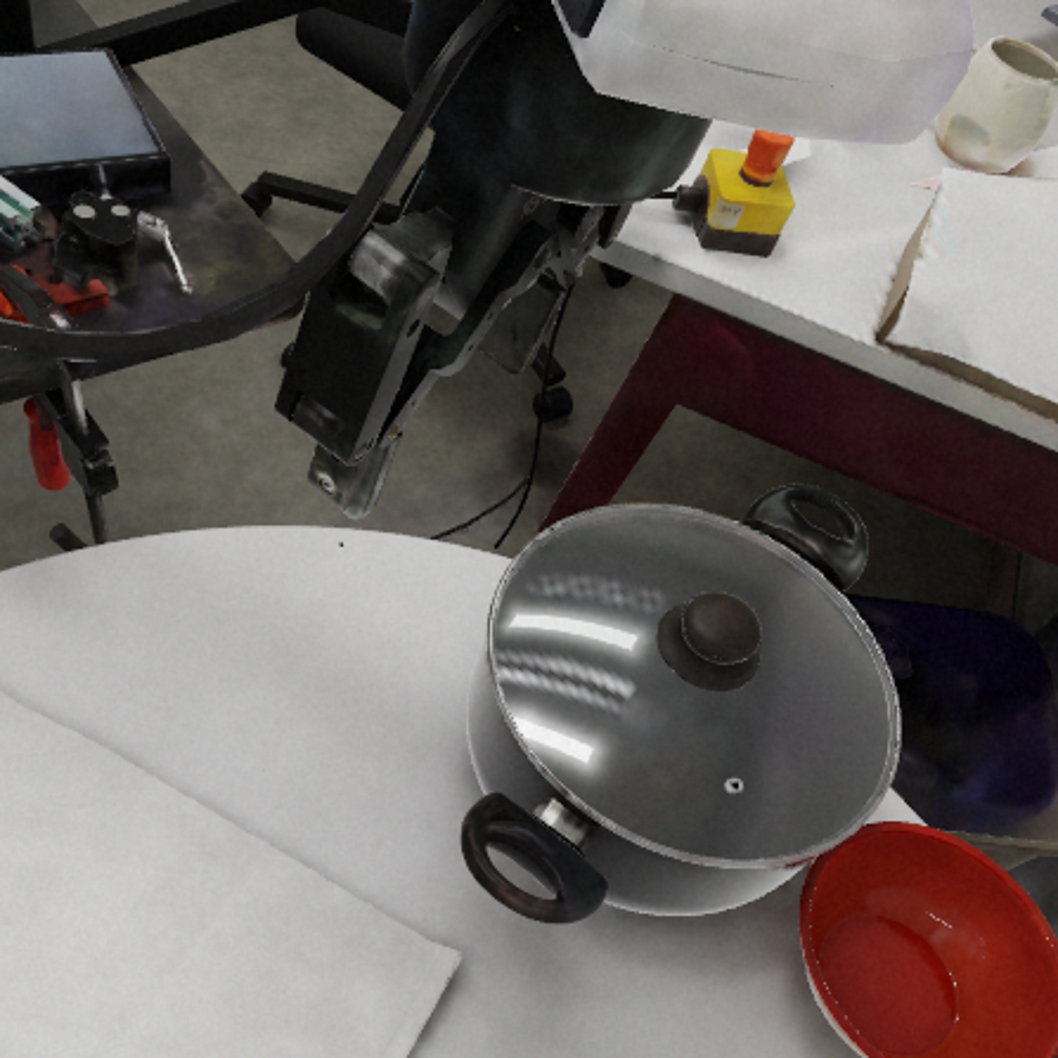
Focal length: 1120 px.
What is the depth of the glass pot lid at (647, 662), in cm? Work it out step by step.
True span ≈ 24.4 cm
Edge pixels: (497, 587), (889, 783)
Apparent span = √((889 - 497)² + (783 - 587)²) = 438 px
Depth = focal length · true span / apparent span = 1120 · 24.4 / 438 = 62.4 cm
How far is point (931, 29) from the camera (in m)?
0.179
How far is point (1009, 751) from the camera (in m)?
1.365
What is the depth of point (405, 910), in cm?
64.8
